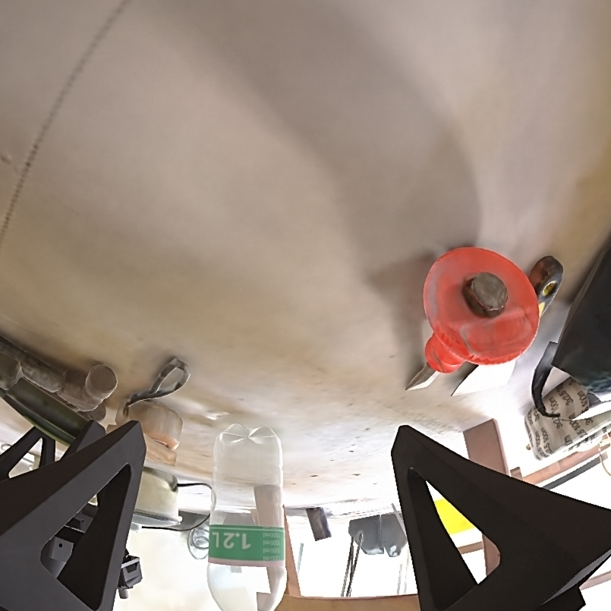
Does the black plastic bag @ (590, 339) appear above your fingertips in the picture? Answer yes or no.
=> Yes.
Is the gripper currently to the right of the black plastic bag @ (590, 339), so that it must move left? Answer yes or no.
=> No.
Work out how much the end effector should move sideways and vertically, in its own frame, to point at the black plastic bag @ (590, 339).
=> Right 280mm; down 33mm.
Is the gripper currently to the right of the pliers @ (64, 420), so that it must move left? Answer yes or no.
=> Yes.
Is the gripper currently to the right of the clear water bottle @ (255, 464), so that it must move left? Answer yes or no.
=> Yes.
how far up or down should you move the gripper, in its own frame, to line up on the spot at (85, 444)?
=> Down 77mm.
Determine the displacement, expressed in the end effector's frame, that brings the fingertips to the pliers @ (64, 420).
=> Left 132mm; down 62mm; forward 63mm.
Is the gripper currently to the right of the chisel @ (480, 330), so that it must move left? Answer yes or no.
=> No.
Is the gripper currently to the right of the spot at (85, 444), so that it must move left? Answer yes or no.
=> Yes.
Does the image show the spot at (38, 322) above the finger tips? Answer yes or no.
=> Yes.
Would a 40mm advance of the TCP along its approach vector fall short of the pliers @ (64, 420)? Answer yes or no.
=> Yes.
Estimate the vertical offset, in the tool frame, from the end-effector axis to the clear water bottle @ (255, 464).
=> Down 213mm.
